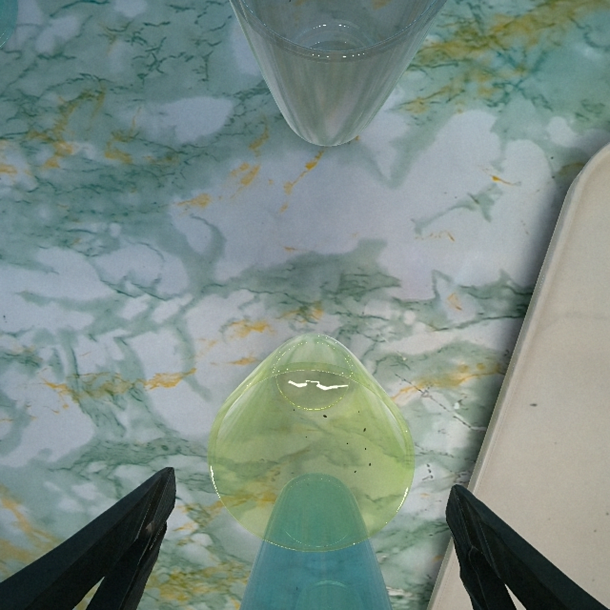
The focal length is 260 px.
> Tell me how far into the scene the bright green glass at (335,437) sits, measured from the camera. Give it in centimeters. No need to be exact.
Approx. 15 centimeters
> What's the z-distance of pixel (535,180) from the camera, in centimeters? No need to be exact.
Approx. 15 centimeters
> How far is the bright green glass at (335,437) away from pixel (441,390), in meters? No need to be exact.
Approx. 0.08 meters
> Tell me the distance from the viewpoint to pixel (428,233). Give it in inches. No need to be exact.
Approx. 6 inches
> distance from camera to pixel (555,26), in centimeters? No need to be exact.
Approx. 14 centimeters
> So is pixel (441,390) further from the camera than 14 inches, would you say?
No
